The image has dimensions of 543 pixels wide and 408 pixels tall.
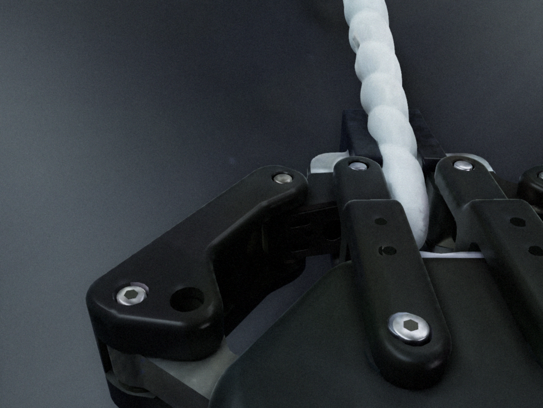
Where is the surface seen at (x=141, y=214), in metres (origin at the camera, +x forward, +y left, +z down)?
(0.179, 0.045, 0.004)

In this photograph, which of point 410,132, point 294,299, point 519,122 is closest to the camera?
point 410,132

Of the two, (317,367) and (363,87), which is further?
(363,87)

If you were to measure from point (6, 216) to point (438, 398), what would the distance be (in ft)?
0.520

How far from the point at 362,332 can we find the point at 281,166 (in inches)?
2.10

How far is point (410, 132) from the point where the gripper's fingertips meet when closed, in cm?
3.2

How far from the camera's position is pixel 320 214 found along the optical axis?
123 mm

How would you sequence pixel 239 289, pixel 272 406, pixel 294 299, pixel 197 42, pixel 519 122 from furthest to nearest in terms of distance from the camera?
pixel 197 42
pixel 519 122
pixel 294 299
pixel 239 289
pixel 272 406

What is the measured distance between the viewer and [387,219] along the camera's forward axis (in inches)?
3.91

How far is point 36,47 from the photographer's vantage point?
0.222 meters

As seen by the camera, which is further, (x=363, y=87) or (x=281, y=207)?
(x=363, y=87)

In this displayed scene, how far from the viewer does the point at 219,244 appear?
102 mm

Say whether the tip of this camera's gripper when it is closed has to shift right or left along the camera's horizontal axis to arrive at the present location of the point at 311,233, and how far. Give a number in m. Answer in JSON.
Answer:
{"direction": "left", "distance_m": 0.025}

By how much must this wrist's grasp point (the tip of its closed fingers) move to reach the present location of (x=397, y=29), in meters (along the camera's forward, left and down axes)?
(0.049, -0.019, -0.051)

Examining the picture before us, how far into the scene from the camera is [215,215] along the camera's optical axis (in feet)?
0.357

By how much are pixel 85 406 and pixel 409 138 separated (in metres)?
0.116

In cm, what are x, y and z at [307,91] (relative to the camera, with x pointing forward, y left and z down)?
(20.4, -1.4, -4.4)

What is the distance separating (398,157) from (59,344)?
0.369 feet

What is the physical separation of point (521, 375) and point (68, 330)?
0.129 m

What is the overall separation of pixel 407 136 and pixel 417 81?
76 millimetres

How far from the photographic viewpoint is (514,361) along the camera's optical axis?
7.9cm

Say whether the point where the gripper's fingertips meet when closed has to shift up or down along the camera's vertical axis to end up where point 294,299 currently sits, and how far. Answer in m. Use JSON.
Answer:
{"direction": "down", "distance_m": 0.051}

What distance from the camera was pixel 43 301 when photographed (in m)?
0.164

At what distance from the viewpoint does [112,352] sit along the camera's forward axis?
91 mm

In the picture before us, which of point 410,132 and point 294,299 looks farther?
point 294,299

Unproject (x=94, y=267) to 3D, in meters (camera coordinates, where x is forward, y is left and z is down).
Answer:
(0.169, 0.057, 0.020)

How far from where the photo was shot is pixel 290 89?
0.673 feet
